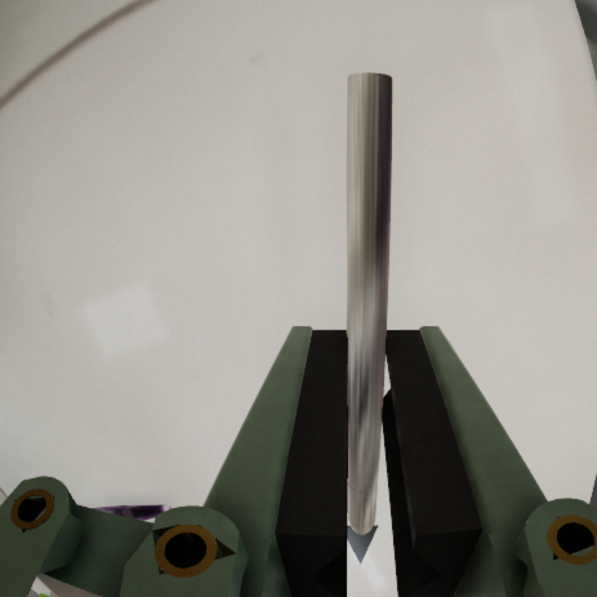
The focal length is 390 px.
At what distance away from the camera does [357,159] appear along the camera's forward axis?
0.06 meters

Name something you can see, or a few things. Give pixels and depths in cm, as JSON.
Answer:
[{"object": "silver craft knife", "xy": [361, 192], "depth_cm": 6.4}]

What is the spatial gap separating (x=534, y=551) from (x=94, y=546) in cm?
4.4

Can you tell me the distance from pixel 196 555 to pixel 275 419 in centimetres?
2.5

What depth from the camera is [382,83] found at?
5.7 cm

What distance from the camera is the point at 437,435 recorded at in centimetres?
4.9

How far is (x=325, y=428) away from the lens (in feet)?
0.17

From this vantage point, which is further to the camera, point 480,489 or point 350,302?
point 350,302

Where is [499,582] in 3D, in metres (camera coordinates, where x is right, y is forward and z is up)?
(0.018, 0.026, -0.027)

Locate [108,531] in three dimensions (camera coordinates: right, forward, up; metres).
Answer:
(-0.022, 0.035, -0.025)

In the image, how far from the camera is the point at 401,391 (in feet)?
0.19

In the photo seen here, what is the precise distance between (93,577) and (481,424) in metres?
0.05

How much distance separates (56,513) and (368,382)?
6.2 centimetres

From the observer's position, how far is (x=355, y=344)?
0.249 ft

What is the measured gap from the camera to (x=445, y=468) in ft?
0.14

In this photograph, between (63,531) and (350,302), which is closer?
(63,531)

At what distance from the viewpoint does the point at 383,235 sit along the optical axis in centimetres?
6.7
